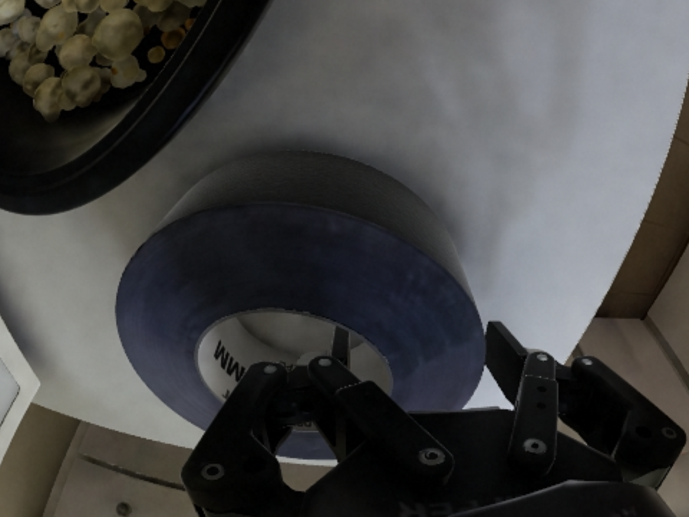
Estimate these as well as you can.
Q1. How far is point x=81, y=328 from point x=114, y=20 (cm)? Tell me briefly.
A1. 20.4 centimeters

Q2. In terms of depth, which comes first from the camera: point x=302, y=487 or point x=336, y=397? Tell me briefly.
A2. Point x=336, y=397 is the nearer one.

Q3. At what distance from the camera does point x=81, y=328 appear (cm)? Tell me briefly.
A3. It's roughly 19.6 centimeters from the lens.

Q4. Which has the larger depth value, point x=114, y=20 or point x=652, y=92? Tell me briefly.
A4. It's point x=652, y=92.

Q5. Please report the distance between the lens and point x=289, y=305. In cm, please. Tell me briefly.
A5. Around 11.1 centimeters.

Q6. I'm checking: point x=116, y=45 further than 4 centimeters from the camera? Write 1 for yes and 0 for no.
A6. 1

